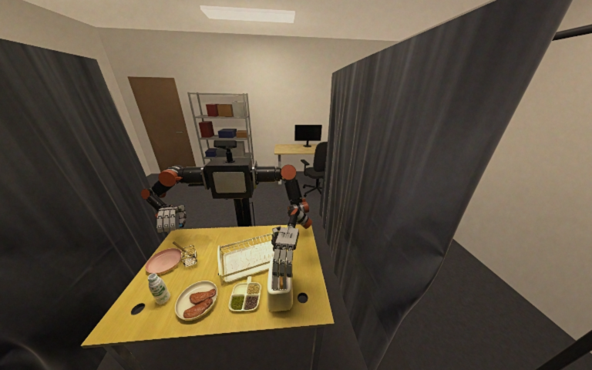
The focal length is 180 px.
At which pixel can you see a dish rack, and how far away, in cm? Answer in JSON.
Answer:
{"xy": [219, 274], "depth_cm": 105.8}

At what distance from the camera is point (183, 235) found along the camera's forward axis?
1.476 meters

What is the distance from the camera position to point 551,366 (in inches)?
21.04

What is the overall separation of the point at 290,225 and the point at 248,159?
722 millimetres

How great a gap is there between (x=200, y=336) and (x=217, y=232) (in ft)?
2.463

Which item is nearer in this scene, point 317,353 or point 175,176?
point 317,353

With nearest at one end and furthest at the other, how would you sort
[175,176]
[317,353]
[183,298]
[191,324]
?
[191,324] → [183,298] → [317,353] → [175,176]

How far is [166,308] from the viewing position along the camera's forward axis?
0.974 meters

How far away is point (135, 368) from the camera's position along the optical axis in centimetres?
102.7

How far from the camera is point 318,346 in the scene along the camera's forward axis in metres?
1.068

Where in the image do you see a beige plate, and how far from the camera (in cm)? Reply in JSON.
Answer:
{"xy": [183, 302], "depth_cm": 100.1}

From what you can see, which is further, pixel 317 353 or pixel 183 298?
pixel 317 353

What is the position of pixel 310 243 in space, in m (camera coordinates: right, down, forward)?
(0.113, 0.466, 1.417)

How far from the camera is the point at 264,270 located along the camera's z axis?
119.3cm

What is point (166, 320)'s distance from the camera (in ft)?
3.035

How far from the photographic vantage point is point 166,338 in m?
0.860

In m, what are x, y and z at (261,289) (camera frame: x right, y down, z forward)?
(-0.207, 0.630, 1.080)

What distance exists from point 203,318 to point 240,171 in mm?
899

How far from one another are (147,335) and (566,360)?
1543mm
